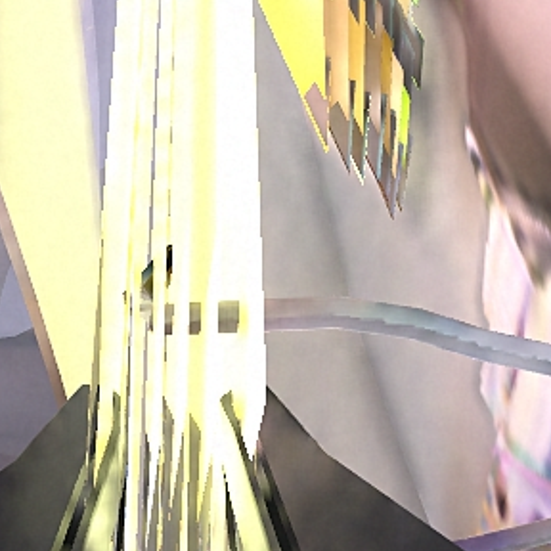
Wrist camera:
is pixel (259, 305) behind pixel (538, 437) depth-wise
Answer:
No.
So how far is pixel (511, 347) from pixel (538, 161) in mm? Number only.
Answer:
61
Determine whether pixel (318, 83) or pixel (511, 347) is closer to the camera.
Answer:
pixel (511, 347)
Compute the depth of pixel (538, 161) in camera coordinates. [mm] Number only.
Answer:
215
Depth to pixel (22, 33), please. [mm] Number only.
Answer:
183
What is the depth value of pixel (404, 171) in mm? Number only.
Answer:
304
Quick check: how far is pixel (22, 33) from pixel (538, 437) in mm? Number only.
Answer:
133
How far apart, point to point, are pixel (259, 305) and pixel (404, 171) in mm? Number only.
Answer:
175
